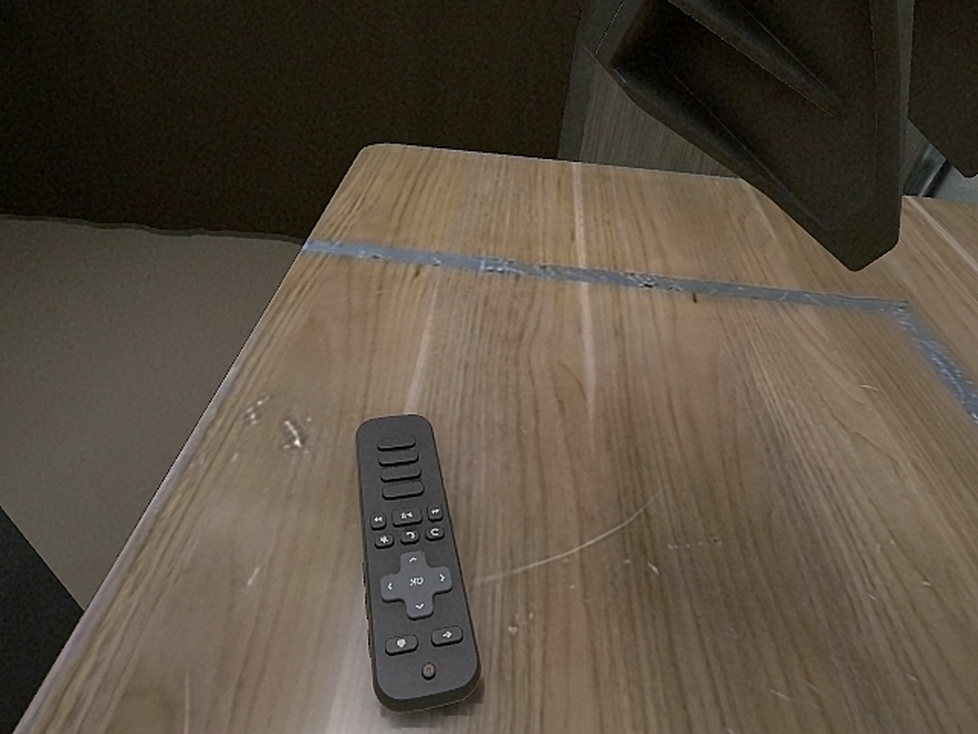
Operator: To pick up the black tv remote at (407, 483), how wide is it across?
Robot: 4.1 cm
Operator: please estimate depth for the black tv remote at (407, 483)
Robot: 27.9 cm
